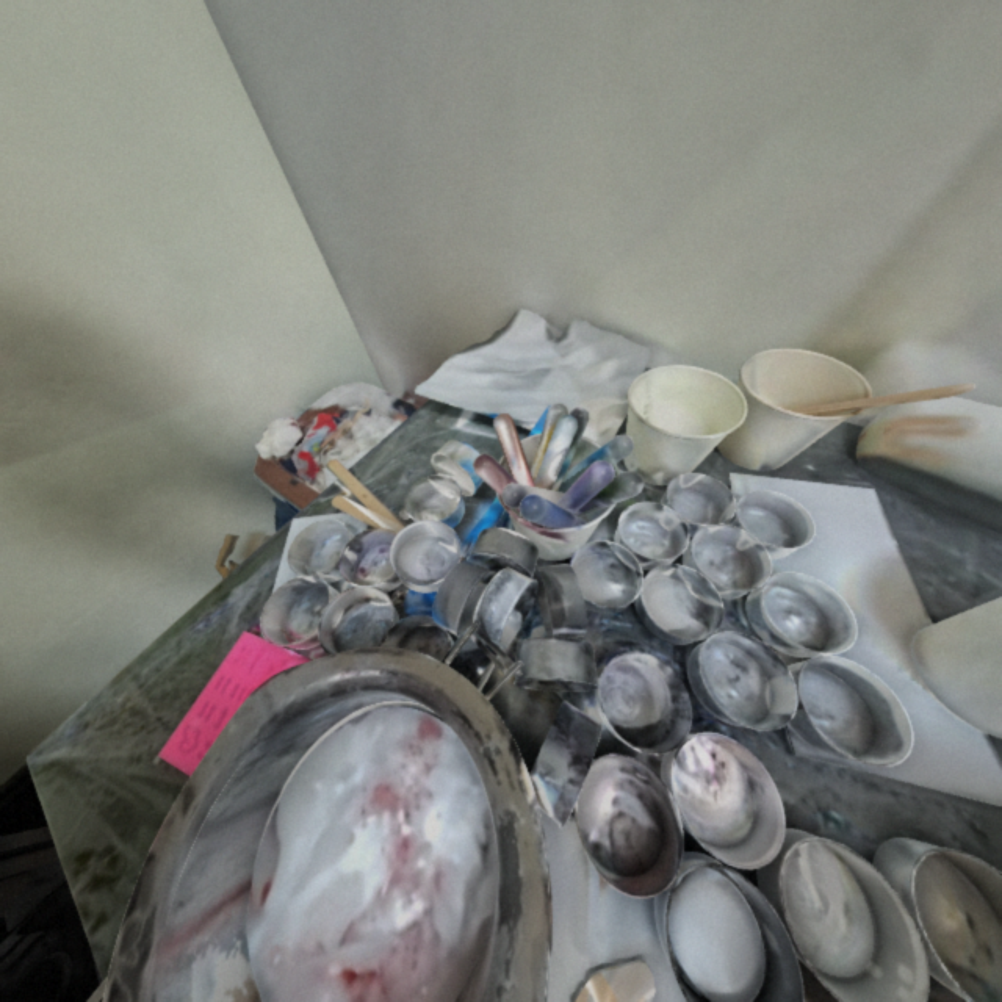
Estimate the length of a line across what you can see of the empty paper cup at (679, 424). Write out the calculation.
True size ≈ 6.8 cm
Edge pixels: (635, 379), (707, 454)
Size in the image = sqrt((707 - 635)^2 + (454 - 379)^2) = 104 px
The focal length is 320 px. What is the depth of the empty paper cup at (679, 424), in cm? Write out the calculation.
Depth = focal length * true size / size in the image = 320 * 6.8 / 104 = 20.9 cm
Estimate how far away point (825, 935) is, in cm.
12.2
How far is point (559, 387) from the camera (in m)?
0.312
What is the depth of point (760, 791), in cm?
14.1
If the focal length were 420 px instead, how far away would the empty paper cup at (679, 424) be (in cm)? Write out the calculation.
Depth = focal length * true size / size in the image = 420 * 6.8 / 104 = 27.5 cm
